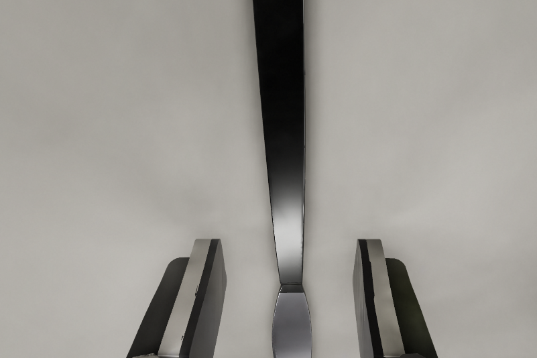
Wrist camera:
Is the gap between the fingertips and pixel <10, 49> smaller than 3 inches? Write 1 for yes and 0 for no.
0
